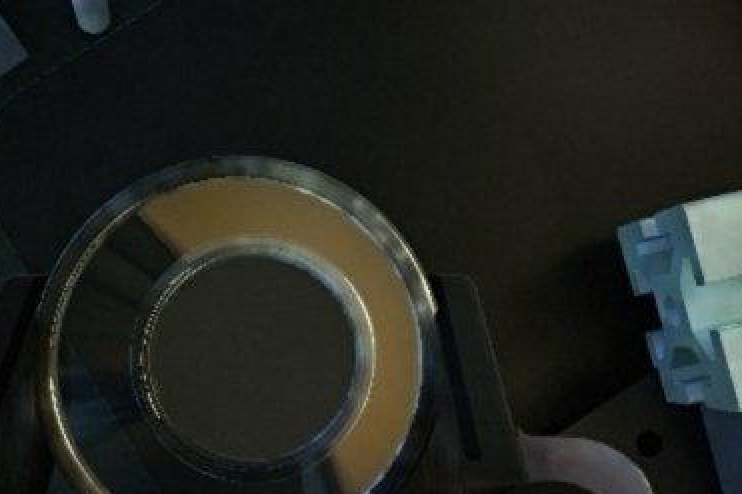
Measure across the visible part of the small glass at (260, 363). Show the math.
Actual span ~ 4.7 cm
Edges: (36, 360), (433, 367)
Apparent span = sqrt((433 - 36)**2 + (367 - 360)**2) = 397 px
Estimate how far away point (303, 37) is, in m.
0.236
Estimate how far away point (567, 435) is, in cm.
21.6
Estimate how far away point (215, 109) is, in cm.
23.5
